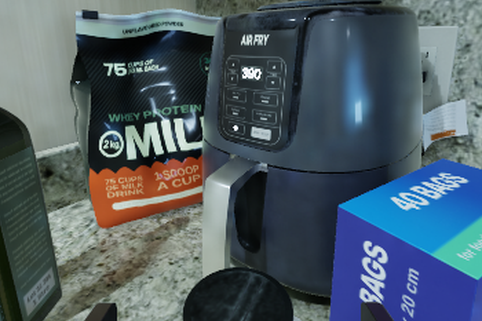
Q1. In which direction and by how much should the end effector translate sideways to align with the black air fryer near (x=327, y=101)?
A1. Right 3.2 in.

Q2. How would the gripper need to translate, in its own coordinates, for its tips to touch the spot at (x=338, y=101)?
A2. Right 3.6 in, up 3.3 in and forward 6.4 in.

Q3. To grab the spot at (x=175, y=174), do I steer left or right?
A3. Left.

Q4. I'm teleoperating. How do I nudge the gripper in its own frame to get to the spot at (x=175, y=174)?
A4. Left 4.1 in, down 1.2 in and forward 15.7 in.

